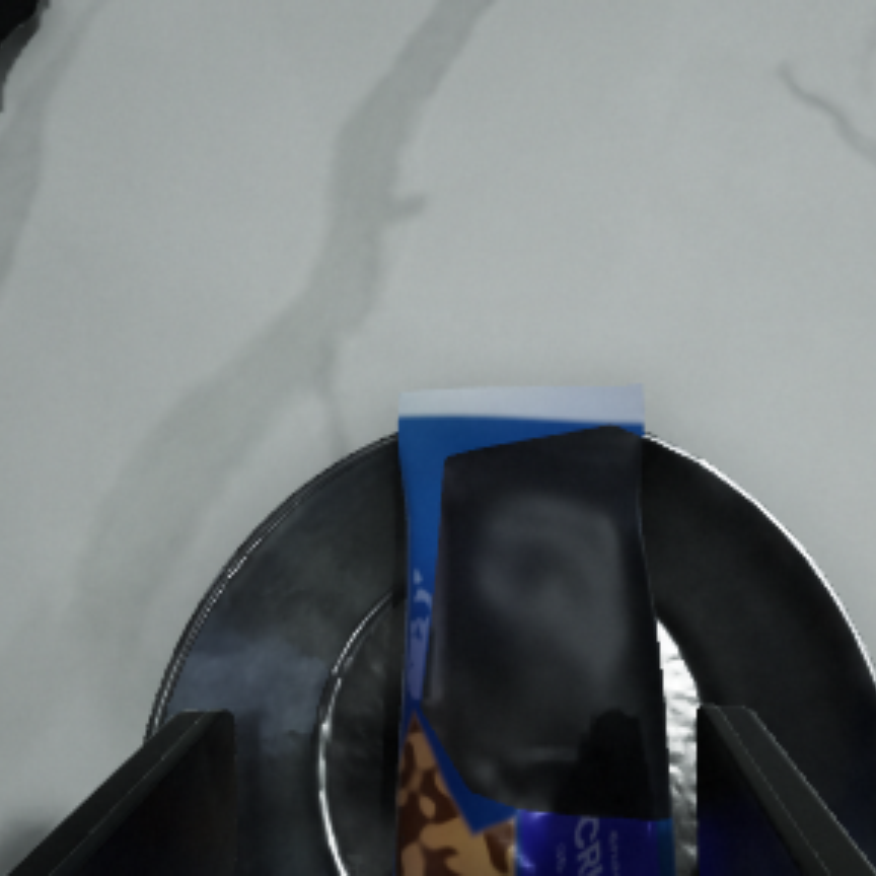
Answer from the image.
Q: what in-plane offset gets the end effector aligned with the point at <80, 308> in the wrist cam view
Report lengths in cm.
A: left 10.9cm, up 7.0cm
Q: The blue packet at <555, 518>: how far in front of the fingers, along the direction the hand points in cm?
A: ~3.3cm
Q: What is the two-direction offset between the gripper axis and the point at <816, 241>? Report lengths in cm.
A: right 8.9cm, up 8.9cm
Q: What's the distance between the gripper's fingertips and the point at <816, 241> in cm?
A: ~16.0cm
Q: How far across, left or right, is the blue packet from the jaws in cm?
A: right 1.3cm
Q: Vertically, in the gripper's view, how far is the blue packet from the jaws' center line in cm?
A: up 2.5cm
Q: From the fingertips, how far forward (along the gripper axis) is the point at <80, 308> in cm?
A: ~9.3cm
